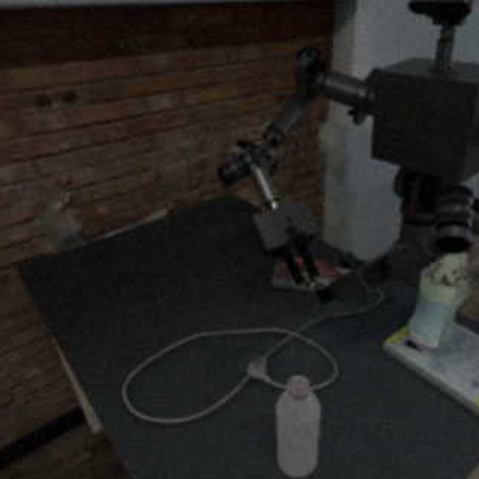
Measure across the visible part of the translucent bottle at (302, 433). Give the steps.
Physical size ≈ 6.8 cm
Endpoints: (276, 433), (319, 433)
Apparent size = 319 - 276 = 43 px
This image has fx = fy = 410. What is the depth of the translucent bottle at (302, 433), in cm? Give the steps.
Depth = focal length · physical size / apparent size = 410 · 6.8 / 43 = 64.8 cm
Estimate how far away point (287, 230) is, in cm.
89.0
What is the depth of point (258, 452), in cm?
72.0
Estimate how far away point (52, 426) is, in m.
1.55
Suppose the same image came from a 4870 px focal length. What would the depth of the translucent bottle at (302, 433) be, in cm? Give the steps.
Depth = focal length · physical size / apparent size = 4870 · 6.8 / 43 = 770.1 cm
